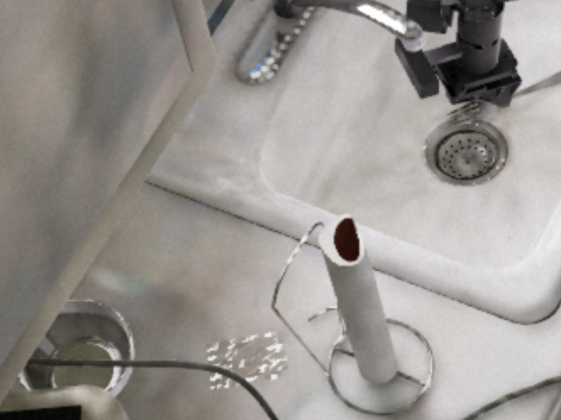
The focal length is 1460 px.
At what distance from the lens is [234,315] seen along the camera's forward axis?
1.704 meters

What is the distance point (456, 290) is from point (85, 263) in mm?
593

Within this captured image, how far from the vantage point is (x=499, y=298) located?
165.0cm

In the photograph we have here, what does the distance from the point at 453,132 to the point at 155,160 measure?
0.874 meters

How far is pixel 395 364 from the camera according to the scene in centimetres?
162.1

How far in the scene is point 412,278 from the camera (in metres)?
1.690

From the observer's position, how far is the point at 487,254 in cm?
191.0

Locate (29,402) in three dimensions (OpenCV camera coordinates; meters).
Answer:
(-0.258, 0.198, 1.488)

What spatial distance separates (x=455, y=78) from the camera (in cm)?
192.3

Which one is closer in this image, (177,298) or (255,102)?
(177,298)

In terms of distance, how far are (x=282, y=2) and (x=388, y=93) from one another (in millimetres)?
259

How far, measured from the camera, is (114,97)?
3.766 ft

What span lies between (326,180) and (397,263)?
322 mm

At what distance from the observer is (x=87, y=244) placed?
1.193 meters

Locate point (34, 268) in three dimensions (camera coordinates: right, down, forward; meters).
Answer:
(-0.191, 0.045, 1.125)
